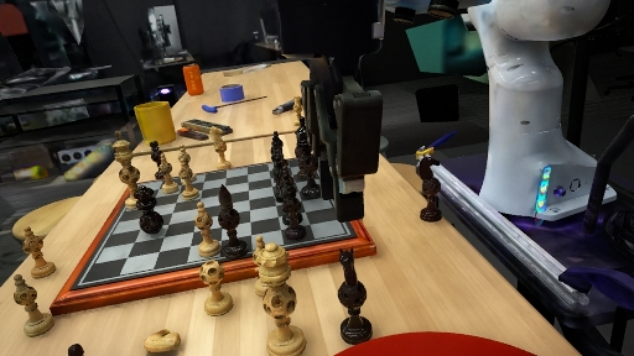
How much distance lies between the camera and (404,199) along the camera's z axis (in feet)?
2.17

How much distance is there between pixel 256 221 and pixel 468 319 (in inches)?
12.16

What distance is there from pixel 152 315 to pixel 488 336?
0.34 metres

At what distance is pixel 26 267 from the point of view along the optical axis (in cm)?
59.5

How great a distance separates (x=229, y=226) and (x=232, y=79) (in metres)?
1.77

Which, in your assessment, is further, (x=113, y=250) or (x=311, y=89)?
(x=113, y=250)

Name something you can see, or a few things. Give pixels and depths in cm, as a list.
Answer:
- blue tape roll [233, 92]: 157.6 cm

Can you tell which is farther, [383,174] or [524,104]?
[383,174]

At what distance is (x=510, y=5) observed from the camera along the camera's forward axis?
24.65 inches

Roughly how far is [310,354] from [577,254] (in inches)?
18.43

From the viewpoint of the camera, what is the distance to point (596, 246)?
2.133ft

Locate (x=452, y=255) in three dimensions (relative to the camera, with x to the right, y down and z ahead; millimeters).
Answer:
(160, 91, 508)

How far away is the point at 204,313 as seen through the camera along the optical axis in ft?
1.50

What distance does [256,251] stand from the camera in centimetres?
46.3

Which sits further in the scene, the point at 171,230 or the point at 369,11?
the point at 171,230

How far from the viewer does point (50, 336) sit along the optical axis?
1.478 ft

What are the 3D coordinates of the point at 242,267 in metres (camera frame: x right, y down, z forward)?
(-0.088, 0.105, 0.506)

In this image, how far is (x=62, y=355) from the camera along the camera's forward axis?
16.62 inches
